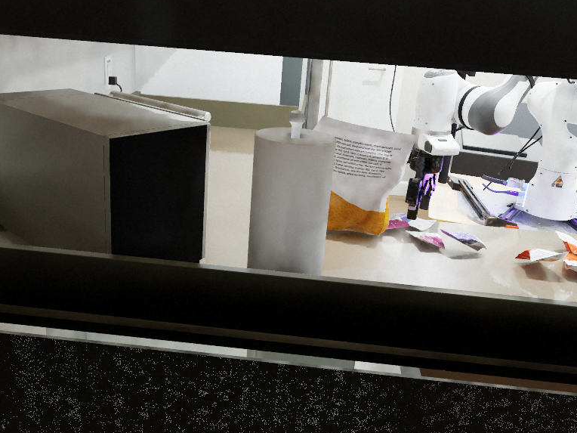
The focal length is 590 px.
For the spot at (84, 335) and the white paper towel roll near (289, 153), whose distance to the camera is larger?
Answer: the spot at (84, 335)
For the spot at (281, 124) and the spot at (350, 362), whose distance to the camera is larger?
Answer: the spot at (281, 124)
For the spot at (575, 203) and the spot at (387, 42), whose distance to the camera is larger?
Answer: the spot at (575, 203)
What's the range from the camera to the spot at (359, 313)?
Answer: 0.92 m
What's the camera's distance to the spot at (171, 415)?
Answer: 1.00 m
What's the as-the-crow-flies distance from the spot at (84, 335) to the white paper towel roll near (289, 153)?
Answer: 1.44 m
